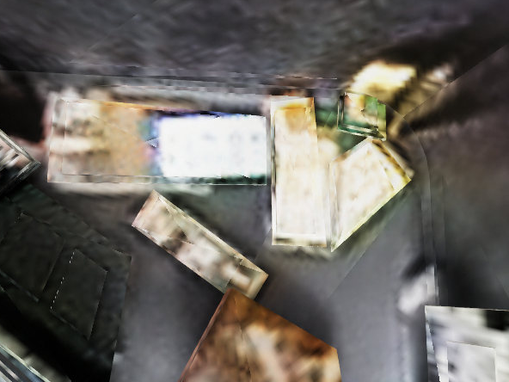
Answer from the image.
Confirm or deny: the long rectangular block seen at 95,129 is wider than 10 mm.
Yes
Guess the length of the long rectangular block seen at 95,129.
68 mm
